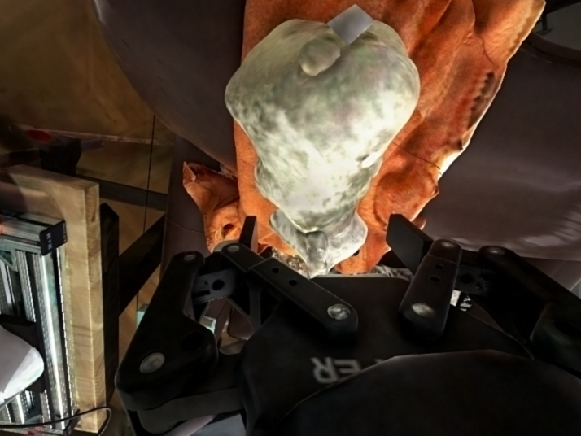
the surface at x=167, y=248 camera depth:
48.0 centimetres
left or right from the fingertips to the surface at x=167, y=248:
left
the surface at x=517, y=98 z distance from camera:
20.9 centimetres
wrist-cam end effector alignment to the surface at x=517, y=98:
right 17.9 centimetres, up 8.3 centimetres
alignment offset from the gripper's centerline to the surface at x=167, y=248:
left 24.9 centimetres, down 18.3 centimetres
